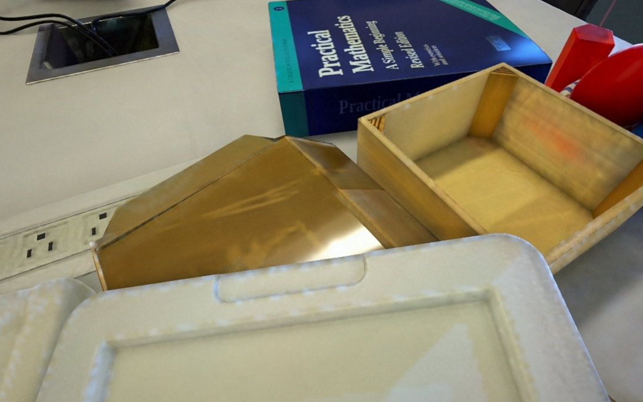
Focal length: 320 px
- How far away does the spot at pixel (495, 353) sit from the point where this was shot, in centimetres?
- Maybe 10.8 cm.
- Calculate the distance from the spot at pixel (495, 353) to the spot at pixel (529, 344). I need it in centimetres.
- About 1.1 cm apart.
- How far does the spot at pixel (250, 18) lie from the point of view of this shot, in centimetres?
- Roughly 46.5 cm.
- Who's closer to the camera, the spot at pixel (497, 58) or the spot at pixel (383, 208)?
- Should be the spot at pixel (383, 208).
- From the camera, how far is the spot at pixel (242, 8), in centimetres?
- The spot at pixel (242, 8) sits about 49.0 cm away.
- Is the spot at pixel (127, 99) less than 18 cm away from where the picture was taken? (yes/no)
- no
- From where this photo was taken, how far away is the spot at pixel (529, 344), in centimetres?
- I'd estimate 10.3 cm.
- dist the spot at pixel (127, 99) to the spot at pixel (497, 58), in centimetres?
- 35.8 cm or so.
